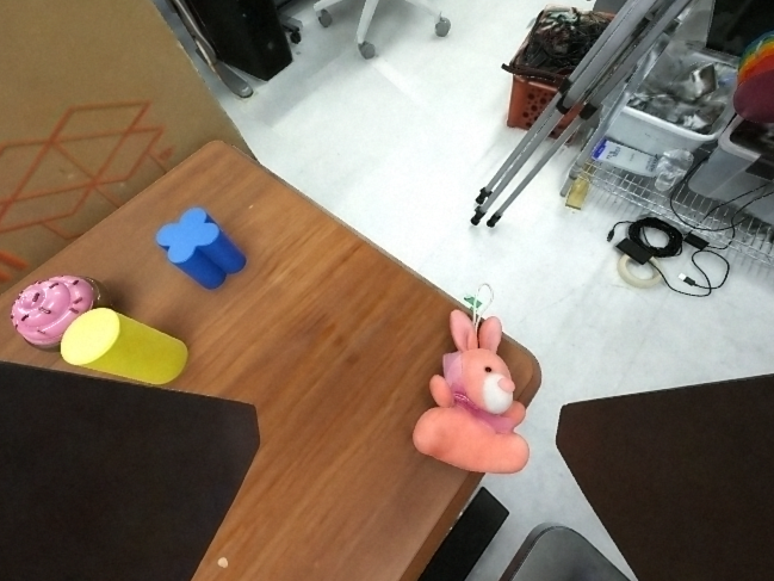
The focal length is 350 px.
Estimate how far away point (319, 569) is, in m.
0.173
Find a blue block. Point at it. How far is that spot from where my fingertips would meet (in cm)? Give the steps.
Where the fingertips would meet: at (408, 423), depth ~ 8.4 cm
Blue block: at (217, 259), depth ~ 23.8 cm
Forward = object depth - fingertip depth = 23.8 - 8.4 = 15.4 cm
Right of the fingertips ~ -12.4 cm
Down from the fingertips ~ -4.3 cm
Distance = sqrt(forward**2 + right**2 + down**2) = sqrt(15.4**2 + (-12.4)**2 + (-4.3)**2) = 20.2 cm
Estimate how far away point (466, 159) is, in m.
1.286
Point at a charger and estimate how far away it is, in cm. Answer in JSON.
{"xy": [626, 245], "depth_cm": 102.6}
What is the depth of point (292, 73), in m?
1.626
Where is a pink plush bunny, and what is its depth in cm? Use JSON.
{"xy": [466, 439], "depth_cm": 16.8}
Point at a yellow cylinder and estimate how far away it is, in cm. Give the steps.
Pixel: (105, 331)
Edges: (118, 375), (132, 319)
Apparent size = sqrt((132 - 118)**2 + (375 - 319)**2) = 58 px
Physical size ~ 3.2 cm
Distance = focal length * physical size / apparent size = 350 * 3.2 / 58 = 19.3 cm
